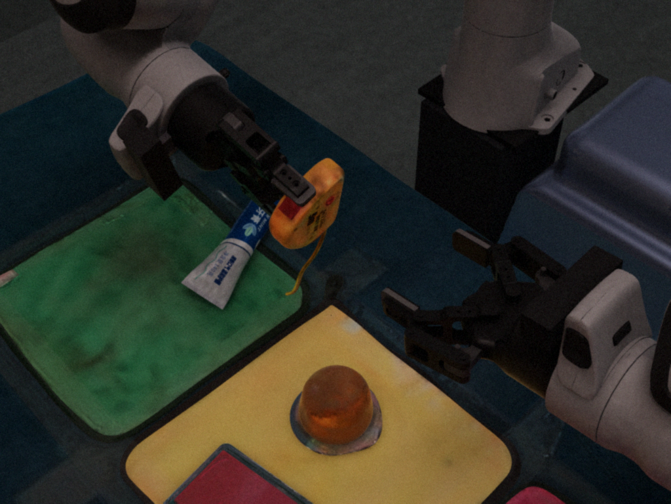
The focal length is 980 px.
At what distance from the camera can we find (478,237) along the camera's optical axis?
85.6 centimetres

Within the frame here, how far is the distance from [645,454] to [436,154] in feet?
2.44

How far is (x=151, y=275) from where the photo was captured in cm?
111.7

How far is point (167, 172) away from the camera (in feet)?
3.09

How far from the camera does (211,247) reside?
3.761ft

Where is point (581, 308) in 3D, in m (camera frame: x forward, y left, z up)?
(0.684, -0.171, -0.039)

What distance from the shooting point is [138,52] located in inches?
37.12

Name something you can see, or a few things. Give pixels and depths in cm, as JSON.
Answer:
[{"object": "toothpaste tube", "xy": [221, 272], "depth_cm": 108.6}, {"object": "yellow tape measure", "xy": [282, 223], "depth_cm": 87.7}]

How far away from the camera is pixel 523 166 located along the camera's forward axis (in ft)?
4.41

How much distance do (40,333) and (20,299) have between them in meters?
0.06

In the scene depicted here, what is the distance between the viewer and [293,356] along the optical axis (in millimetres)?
1039

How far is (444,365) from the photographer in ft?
2.52

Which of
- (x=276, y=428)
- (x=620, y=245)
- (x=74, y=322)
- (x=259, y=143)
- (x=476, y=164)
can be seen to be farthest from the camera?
(x=476, y=164)

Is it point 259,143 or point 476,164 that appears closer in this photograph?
point 259,143

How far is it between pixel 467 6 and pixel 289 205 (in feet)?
1.56

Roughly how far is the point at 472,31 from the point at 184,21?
42.0 cm

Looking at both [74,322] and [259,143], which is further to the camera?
[74,322]

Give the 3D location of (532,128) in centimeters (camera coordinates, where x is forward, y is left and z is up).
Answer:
(128.1, -25.7, 16.0)
